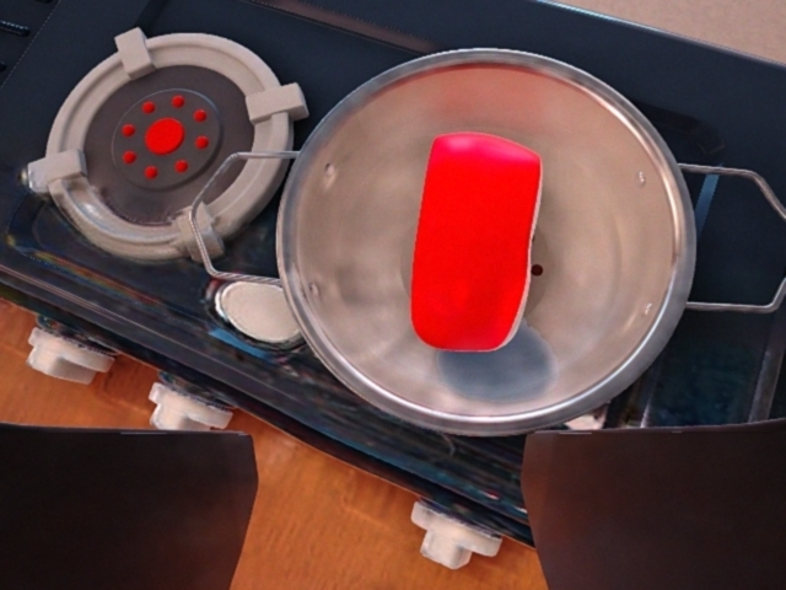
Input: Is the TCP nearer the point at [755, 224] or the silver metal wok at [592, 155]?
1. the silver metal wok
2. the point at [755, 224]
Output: 1. the silver metal wok
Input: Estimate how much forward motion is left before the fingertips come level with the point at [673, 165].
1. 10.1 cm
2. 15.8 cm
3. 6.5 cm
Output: 3. 6.5 cm
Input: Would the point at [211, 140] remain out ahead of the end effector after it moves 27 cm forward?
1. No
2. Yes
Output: 1. No
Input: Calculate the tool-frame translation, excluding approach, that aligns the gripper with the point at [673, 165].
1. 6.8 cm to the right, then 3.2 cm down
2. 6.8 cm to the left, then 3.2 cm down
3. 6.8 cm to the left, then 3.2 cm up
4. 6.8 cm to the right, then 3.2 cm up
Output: 4. 6.8 cm to the right, then 3.2 cm up
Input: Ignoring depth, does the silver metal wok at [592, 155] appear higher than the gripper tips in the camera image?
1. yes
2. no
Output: 1. yes
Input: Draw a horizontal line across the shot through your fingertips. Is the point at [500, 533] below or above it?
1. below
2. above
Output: 1. below
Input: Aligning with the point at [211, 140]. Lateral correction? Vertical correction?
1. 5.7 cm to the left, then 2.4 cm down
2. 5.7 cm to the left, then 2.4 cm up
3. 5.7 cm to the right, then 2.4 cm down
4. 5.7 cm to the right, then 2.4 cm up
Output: 2. 5.7 cm to the left, then 2.4 cm up
